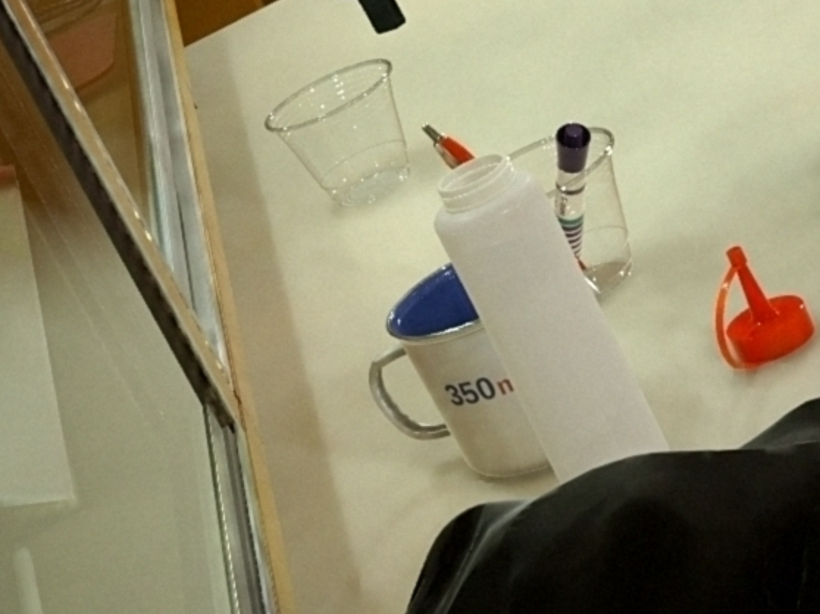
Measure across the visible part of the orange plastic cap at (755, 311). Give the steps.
True size ≈ 5.7 cm
Opposite edges: (727, 251), (777, 358)
Size in pixels = √((777 − 727)² + (358 − 251)²) = 118 px
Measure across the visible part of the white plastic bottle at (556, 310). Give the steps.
True size ≈ 5.2 cm
Opposite edges: (492, 342), (593, 293)
Size in pixels = √((593 − 492)² + (342 − 293)²) = 112 px
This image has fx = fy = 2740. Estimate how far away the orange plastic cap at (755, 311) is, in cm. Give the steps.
Distance = focal length × true size / size in pixels = 2740 × 5.7 / 118 = 132.4 cm
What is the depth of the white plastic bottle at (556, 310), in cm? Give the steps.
Distance = focal length × true size / size in pixels = 2740 × 5.2 / 112 = 127.2 cm
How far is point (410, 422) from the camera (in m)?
1.407
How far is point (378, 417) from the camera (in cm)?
150.1
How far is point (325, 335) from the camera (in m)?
1.659
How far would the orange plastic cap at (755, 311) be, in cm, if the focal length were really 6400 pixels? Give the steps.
Distance = focal length × true size / size in pixels = 6400 × 5.7 / 118 = 309.2 cm
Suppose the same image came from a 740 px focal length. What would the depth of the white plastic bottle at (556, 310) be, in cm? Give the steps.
Distance = focal length × true size / size in pixels = 740 × 5.2 / 112 = 34.4 cm
